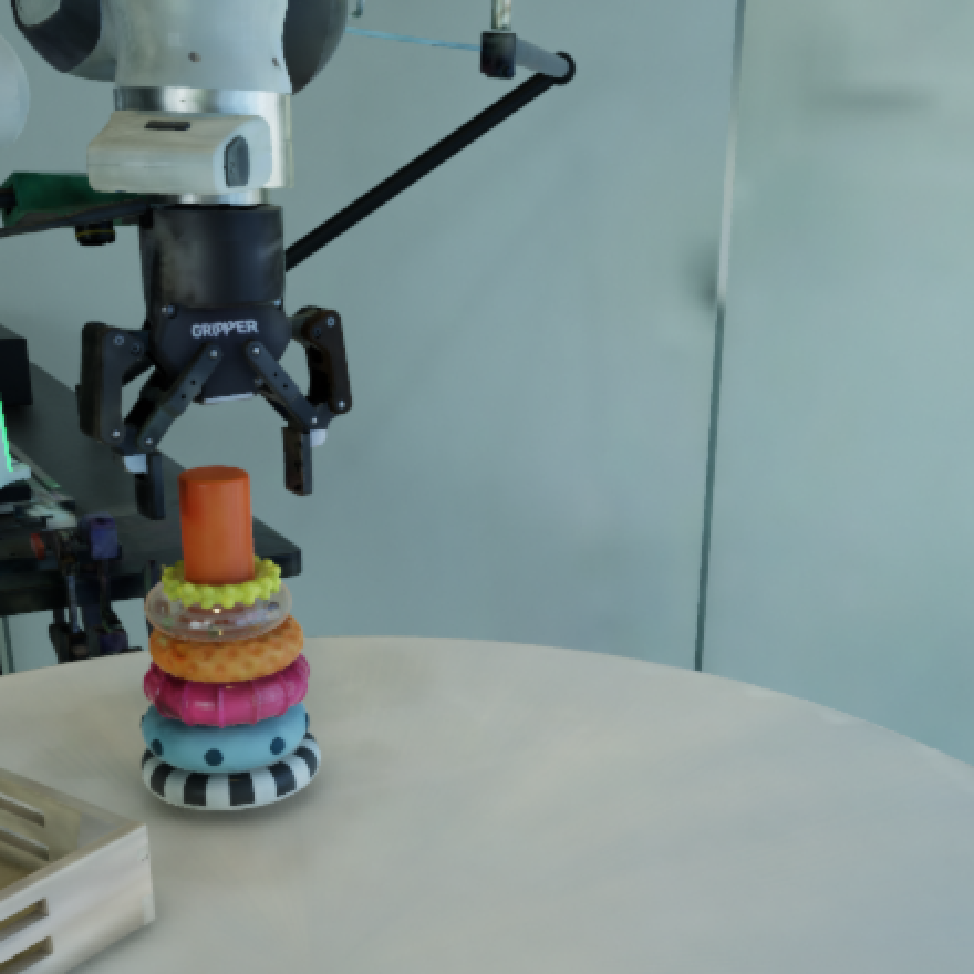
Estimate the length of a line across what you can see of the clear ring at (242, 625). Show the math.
Physical size ~ 8.1 cm
Edges: (143, 612), (289, 612)
Apparent size = 289 - 143 = 146 px
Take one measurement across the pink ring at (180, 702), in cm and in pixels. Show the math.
Physical size ~ 9.0 cm
Edges: (148, 697), (307, 687)
Apparent size = sqrt((307 - 148)**2 + (697 - 687)**2) = 159 px
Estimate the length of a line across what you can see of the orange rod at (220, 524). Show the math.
Physical size ~ 3.8 cm
Edges: (181, 527), (251, 523)
Apparent size = sqrt((251 - 181)**2 + (527 - 523)**2) = 70 px
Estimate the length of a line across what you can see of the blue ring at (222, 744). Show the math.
Physical size ~ 9.1 cm
Edges: (144, 738), (302, 736)
Apparent size = sqrt((302 - 144)**2 + (738 - 736)**2) = 158 px
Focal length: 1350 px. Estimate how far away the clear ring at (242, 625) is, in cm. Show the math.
Distance = focal length * physical size / apparent size = 1350 * 8.1 / 146 = 74.9 cm
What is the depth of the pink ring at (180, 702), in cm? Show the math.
Distance = focal length * physical size / apparent size = 1350 * 9.0 / 159 = 76.4 cm
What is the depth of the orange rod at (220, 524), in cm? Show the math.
Distance = focal length * physical size / apparent size = 1350 * 3.8 / 70 = 73.3 cm
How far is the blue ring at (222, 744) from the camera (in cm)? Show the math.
Distance = focal length * physical size / apparent size = 1350 * 9.1 / 158 = 77.8 cm
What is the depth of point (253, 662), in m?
0.756
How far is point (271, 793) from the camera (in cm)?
78.2
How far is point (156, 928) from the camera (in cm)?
67.6
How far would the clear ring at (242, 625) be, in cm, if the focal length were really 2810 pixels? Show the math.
Distance = focal length * physical size / apparent size = 2810 * 8.1 / 146 = 155.9 cm
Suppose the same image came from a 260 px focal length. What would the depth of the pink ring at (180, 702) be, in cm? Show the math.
Distance = focal length * physical size / apparent size = 260 * 9.0 / 159 = 14.7 cm
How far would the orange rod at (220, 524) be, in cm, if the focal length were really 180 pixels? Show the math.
Distance = focal length * physical size / apparent size = 180 * 3.8 / 70 = 9.8 cm
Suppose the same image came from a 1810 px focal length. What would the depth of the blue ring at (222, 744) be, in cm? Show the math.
Distance = focal length * physical size / apparent size = 1810 * 9.1 / 158 = 104.2 cm
